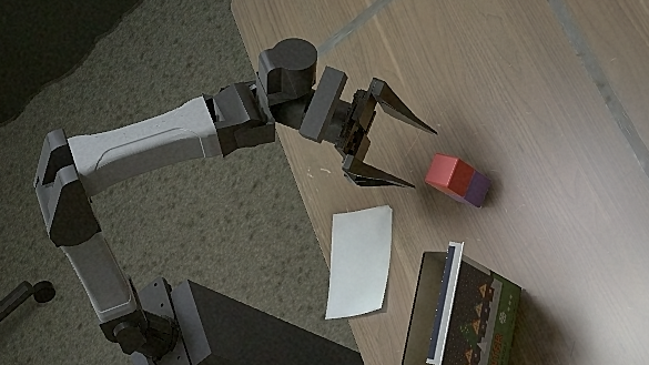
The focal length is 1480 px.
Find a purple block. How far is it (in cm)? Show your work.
Location: (476, 190)
Edges: (461, 201), (478, 171)
Size in pixels = sqrt((478 - 461)^2 + (201 - 171)^2) = 34 px
Actual size: about 4.8 cm
Depth = focal length * actual size / size in pixels = 1480 * 4.8 / 34 = 208.9 cm
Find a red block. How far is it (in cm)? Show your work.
Location: (446, 168)
Edges: (430, 167), (470, 182)
Size in pixels = sqrt((470 - 430)^2 + (182 - 167)^2) = 43 px
Actual size: about 5.6 cm
Depth = focal length * actual size / size in pixels = 1480 * 5.6 / 43 = 192.7 cm
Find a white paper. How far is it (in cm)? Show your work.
Location: (362, 275)
Edges: (355, 314), (363, 209)
Size in pixels = sqrt((363 - 355)^2 + (314 - 209)^2) = 105 px
Actual size: about 15.5 cm
Depth = focal length * actual size / size in pixels = 1480 * 15.5 / 105 = 218.5 cm
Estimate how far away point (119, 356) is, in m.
3.568
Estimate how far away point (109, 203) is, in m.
3.747
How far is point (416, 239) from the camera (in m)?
2.024
